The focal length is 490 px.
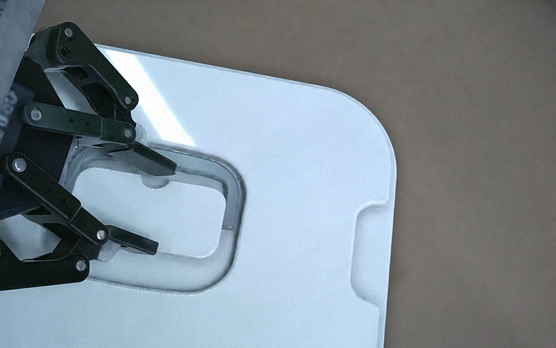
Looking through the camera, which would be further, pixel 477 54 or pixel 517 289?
pixel 477 54

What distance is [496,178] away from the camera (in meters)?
0.370

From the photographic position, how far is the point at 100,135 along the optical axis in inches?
10.17

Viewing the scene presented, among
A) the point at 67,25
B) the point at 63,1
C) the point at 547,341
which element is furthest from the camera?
the point at 63,1

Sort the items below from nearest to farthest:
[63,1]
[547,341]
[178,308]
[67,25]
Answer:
[67,25] → [178,308] → [547,341] → [63,1]

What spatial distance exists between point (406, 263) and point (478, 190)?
8.1 centimetres

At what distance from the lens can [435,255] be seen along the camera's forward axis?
1.135 feet

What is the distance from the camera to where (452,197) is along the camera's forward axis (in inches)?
14.24

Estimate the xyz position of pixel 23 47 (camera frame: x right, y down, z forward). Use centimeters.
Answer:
(-7.8, -3.8, 15.0)

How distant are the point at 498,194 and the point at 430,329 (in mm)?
114

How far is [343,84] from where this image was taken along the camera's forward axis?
384mm

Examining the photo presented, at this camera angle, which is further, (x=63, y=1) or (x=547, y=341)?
(x=63, y=1)

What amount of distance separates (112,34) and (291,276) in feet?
0.749

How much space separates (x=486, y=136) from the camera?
381 mm

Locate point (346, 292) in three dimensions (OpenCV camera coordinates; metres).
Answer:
(0.044, 0.075, 0.314)

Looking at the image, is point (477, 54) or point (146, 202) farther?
point (477, 54)

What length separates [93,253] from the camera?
260 millimetres

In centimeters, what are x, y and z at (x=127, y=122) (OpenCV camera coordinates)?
(-8.7, -3.0, 28.4)

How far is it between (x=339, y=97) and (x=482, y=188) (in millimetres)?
126

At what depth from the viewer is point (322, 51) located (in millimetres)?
391

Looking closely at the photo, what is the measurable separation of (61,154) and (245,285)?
13.5 centimetres

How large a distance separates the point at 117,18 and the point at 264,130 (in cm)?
15.1

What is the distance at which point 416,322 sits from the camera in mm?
330
